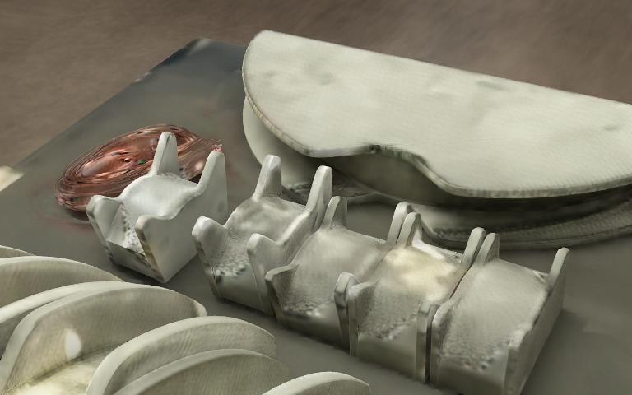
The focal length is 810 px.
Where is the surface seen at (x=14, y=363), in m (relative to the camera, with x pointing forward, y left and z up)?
(0.202, 0.075, -0.041)

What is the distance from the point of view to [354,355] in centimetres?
29.6

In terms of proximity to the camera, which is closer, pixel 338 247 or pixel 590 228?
pixel 338 247

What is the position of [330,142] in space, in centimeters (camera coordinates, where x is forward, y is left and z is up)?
(35.5, -0.6, 2.4)

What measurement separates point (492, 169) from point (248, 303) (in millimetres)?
112

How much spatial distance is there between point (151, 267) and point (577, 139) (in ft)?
0.61

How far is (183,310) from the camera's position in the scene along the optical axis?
25.9cm

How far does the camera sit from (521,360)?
0.26 m

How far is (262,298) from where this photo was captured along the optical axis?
310mm

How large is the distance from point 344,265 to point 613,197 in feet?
0.42

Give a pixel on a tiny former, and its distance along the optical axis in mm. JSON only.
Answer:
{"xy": [317, 287], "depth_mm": 301}

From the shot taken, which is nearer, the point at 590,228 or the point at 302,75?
the point at 590,228

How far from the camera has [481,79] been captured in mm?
390

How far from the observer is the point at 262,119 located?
37.9 centimetres

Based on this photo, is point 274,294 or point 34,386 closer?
point 34,386

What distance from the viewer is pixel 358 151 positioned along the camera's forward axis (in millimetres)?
353

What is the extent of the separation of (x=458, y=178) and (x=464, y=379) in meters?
0.09

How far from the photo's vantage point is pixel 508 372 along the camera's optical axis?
10.26 inches
